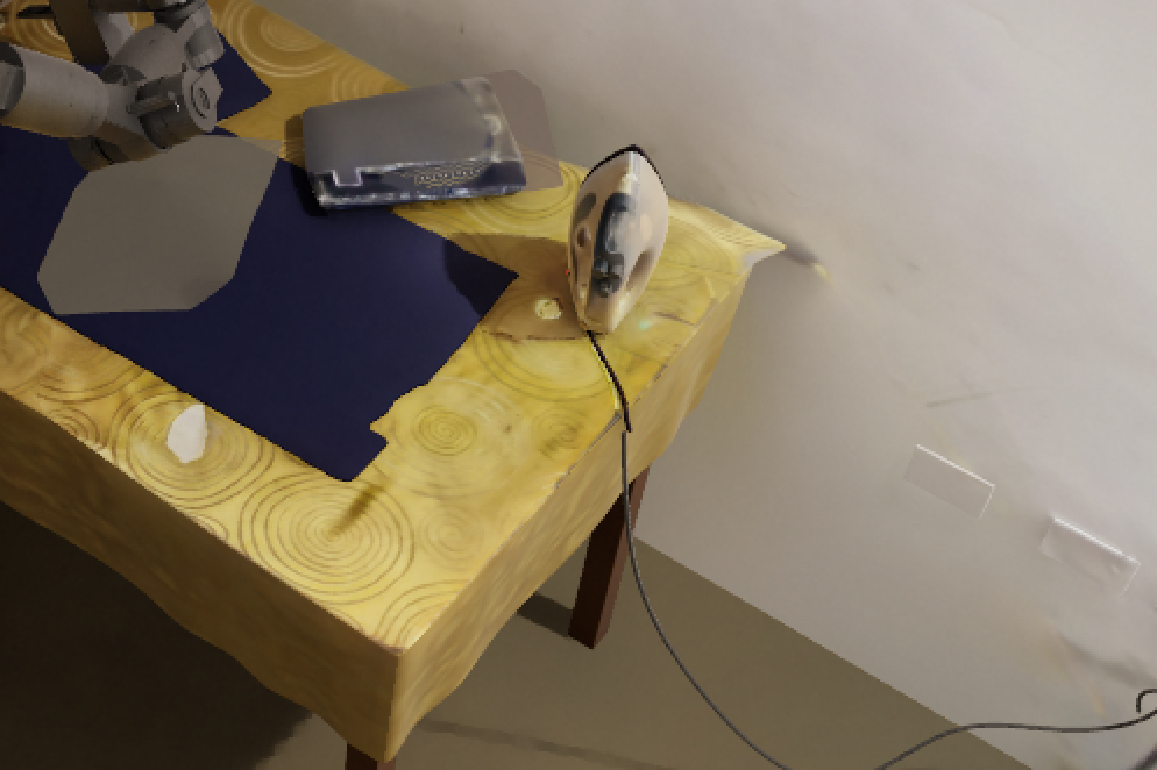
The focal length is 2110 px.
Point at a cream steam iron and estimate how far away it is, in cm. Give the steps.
Pixel: (615, 203)
Edges: (568, 239), (665, 239)
Size in the image = 665 - 568 = 97 px
Physical size ≈ 10.8 cm
Distance from the camera = focal length · physical size / size in the image = 2110 · 10.8 / 97 = 234.9 cm
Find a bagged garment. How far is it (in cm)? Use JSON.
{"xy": [501, 126], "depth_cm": 259.1}
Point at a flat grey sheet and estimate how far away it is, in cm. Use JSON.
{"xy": [133, 233], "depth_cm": 244.8}
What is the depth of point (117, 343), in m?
2.383
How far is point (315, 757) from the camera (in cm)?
296.8
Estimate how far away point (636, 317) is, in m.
2.432
